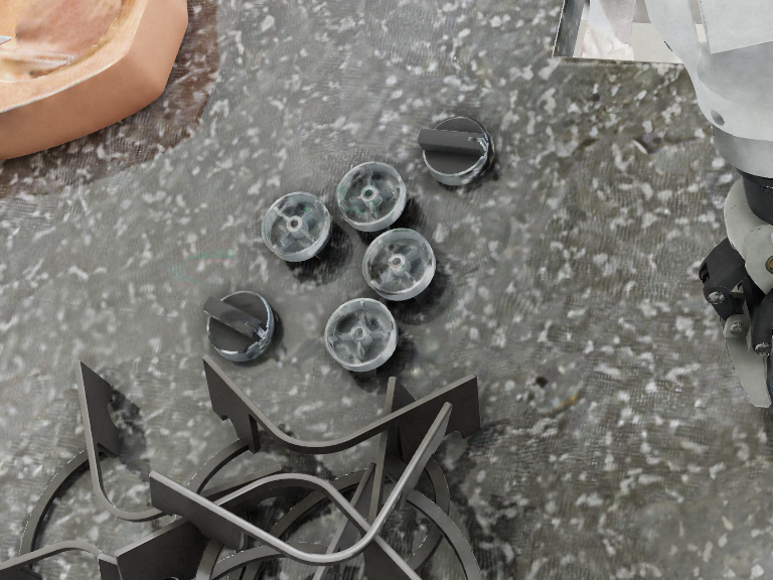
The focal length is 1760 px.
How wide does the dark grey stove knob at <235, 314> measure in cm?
About 4.3 centimeters.
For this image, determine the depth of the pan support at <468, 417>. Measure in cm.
96.2 centimeters or so.
